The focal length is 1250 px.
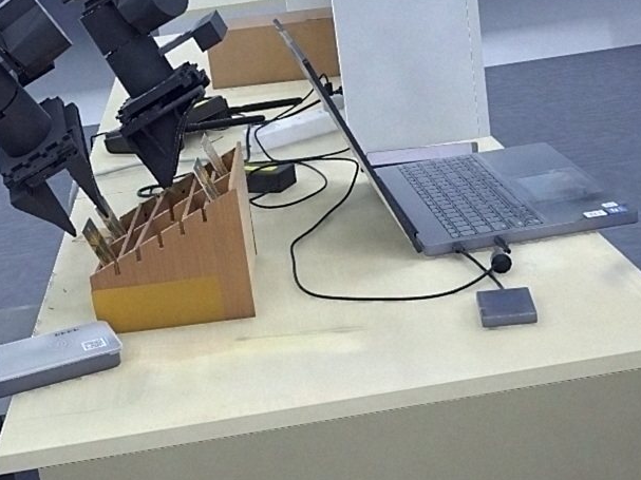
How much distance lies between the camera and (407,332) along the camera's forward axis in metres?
1.16

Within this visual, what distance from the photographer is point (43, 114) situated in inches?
48.14

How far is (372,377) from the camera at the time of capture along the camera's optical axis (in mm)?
1078

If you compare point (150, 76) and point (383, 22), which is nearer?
point (150, 76)

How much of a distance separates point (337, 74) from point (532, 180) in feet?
3.17

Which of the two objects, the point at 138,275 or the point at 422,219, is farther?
the point at 422,219

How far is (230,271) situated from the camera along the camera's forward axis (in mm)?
1230

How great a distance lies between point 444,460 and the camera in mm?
1071

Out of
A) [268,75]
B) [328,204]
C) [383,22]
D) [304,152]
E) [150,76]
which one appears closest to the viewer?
[150,76]

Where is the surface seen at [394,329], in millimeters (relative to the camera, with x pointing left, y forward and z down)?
(-69, 1172, 83)

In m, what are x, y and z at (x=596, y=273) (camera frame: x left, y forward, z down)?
(-0.272, 1.241, 0.033)

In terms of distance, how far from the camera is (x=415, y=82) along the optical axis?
179.0cm

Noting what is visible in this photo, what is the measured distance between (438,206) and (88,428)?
56.8 cm

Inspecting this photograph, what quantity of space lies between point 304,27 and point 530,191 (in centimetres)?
102.5

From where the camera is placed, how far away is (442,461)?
3.513 feet

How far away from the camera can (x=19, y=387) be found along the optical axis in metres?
1.14

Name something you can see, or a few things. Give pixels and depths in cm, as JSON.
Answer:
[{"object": "flat box", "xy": [79, 358], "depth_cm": 115.4}, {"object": "grey laptop", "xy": [491, 186], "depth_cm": 151.9}]

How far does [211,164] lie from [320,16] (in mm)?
1095
